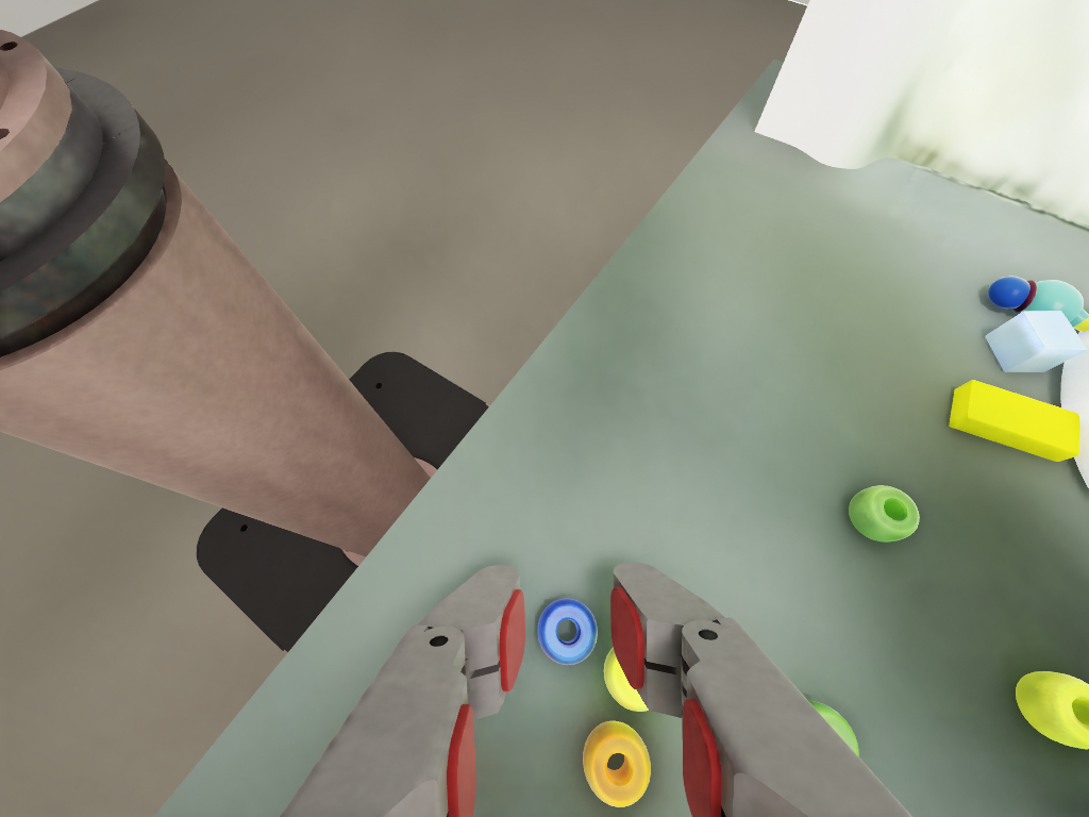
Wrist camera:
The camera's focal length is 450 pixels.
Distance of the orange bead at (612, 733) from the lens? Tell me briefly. Roughly 19.1 cm from the viewpoint.
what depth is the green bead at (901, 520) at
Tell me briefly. Its depth is about 22.7 cm.
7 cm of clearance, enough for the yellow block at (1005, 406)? yes
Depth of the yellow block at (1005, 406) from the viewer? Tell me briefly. I'd estimate 26.1 cm.
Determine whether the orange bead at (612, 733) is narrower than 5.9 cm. yes
